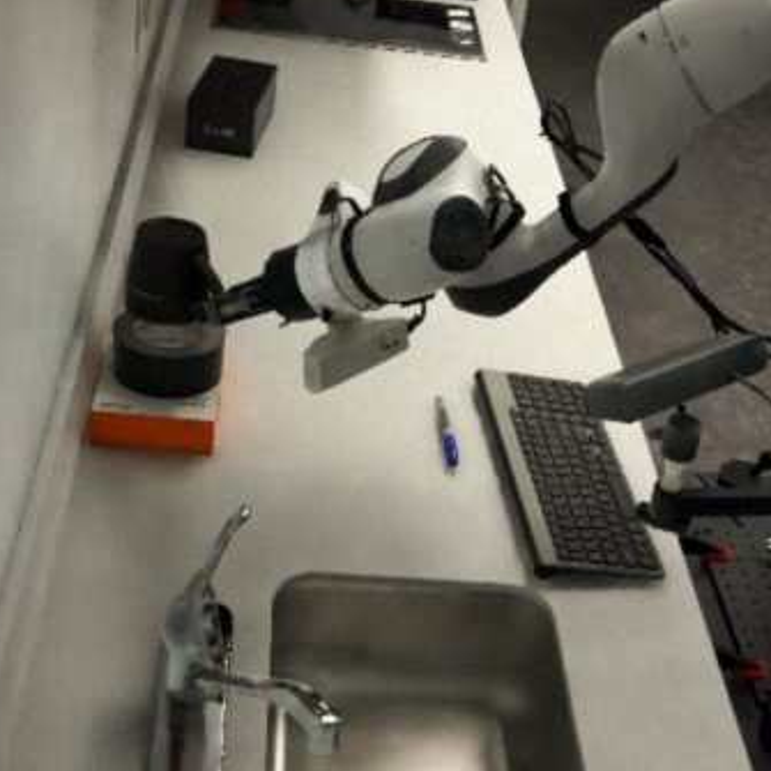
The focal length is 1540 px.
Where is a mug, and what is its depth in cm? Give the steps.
Pixel: (180, 275)
Opposite edges: (174, 218), (174, 326)
Apparent size = 326 - 218 = 108 px
Real size ≈ 11.3 cm
Depth = focal length × real size / apparent size = 1540 × 11.3 / 108 = 161.1 cm
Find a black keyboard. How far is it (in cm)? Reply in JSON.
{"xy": [553, 443], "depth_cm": 169.8}
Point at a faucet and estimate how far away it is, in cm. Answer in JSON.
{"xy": [189, 645], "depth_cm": 123.6}
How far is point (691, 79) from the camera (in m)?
1.34
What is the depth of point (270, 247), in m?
2.03
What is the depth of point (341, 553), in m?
1.50
